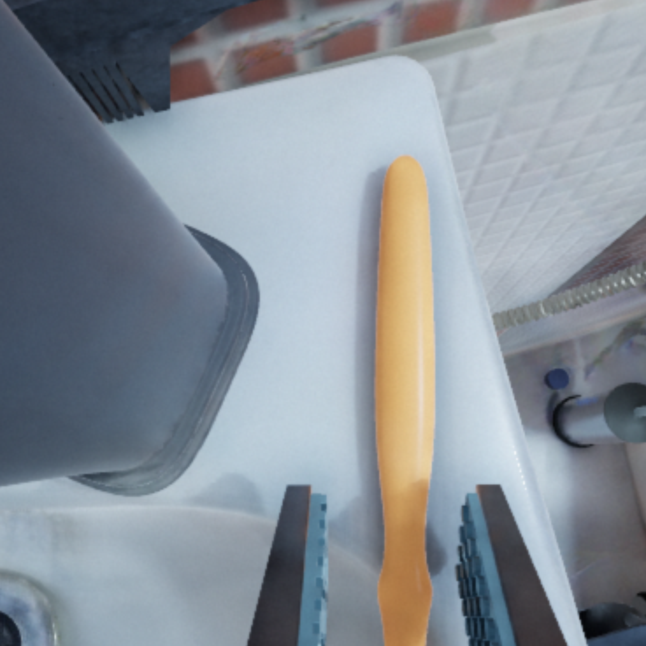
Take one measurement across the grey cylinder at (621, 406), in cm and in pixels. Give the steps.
Actual span ≈ 8.6 cm
Opposite edges: (620, 384), (624, 442)
Apparent span = √((624 - 620)² + (442 - 384)²) = 58 px
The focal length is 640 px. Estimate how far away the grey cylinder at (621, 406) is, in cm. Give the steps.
Depth = focal length × actual span / apparent span = 640 × 8.6 / 58 = 94.9 cm
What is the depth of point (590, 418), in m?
1.05
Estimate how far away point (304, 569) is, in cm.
10.7
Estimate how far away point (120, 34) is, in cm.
13.0
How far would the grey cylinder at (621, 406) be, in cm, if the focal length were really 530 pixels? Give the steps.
Depth = focal length × actual span / apparent span = 530 × 8.6 / 58 = 78.6 cm
